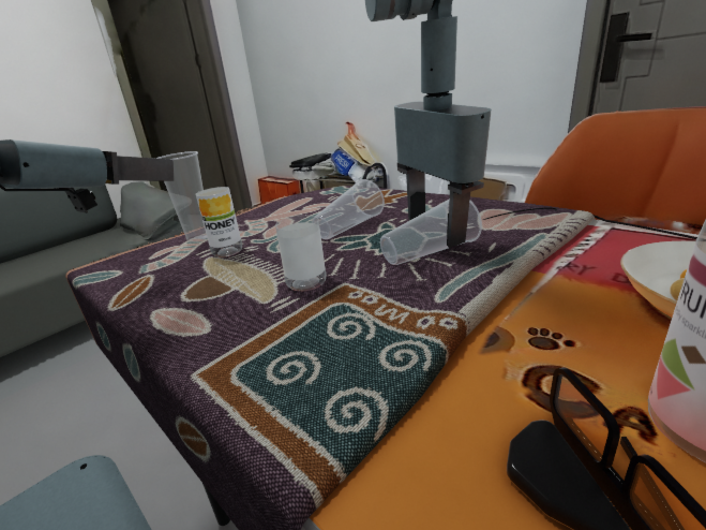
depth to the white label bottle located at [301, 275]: 51 cm.
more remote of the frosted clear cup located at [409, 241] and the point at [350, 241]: The point at [350, 241].
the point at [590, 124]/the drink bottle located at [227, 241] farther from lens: The point at [590, 124].
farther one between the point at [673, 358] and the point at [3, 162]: The point at [3, 162].
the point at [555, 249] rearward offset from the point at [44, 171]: 23 cm.
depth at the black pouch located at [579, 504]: 25 cm.
